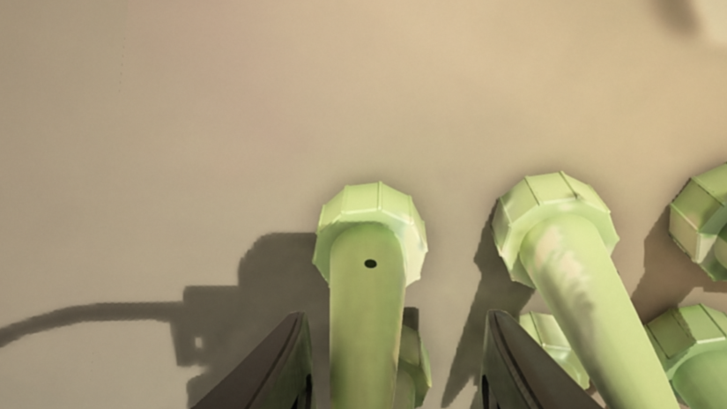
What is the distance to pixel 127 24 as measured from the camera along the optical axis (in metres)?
0.124

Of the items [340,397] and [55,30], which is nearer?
[340,397]

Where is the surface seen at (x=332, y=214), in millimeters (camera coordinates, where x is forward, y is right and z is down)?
(135, -8, 3)

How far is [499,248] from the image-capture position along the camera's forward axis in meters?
0.136

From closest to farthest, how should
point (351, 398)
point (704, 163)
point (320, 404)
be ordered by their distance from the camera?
point (351, 398) → point (704, 163) → point (320, 404)

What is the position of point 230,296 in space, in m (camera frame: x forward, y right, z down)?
(0.166, -0.044, 0.030)

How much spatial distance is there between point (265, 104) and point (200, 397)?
0.121 m

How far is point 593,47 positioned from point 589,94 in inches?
0.48

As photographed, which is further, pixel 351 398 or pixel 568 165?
pixel 568 165

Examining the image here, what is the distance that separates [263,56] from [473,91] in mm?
55

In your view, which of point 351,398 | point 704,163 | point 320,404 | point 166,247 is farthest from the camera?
point 320,404

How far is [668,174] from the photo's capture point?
13.7cm

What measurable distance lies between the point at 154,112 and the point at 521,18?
98 millimetres

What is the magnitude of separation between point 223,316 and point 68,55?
0.299 feet

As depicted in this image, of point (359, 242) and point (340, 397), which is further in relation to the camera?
point (359, 242)

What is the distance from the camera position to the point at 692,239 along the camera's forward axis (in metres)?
0.132

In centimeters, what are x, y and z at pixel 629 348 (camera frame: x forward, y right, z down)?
(9.2, 5.0, 2.7)

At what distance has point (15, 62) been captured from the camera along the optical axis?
13.0 cm

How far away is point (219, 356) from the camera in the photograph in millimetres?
180

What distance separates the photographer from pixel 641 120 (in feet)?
0.427

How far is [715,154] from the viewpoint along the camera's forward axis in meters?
0.134

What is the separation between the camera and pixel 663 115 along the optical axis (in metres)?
0.129

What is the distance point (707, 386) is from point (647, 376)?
0.078 m
